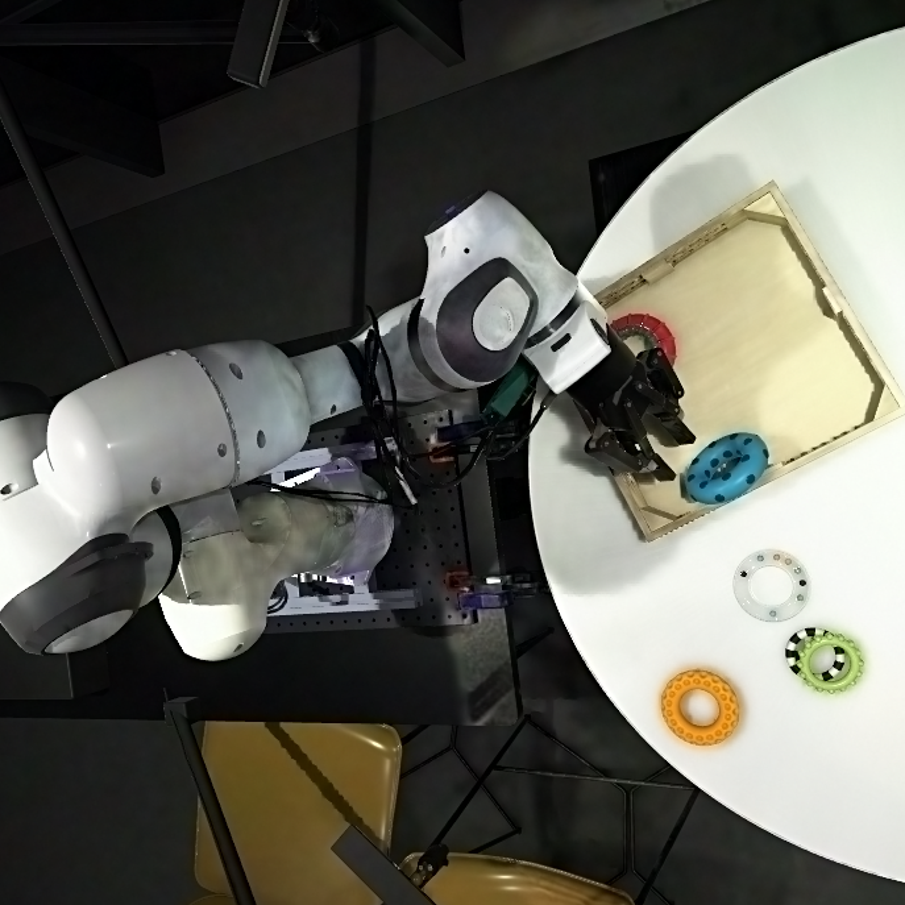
the blue ring at pixel (730, 482) width - 9.5 centimetres.
depth reading for the clear ring at pixel (797, 572) - 99.4 centimetres.
width (the green ring at pixel (812, 644)) - 6.2 centimetres.
the dimpled ring at pixel (731, 713) observed depth - 103.3 centimetres.
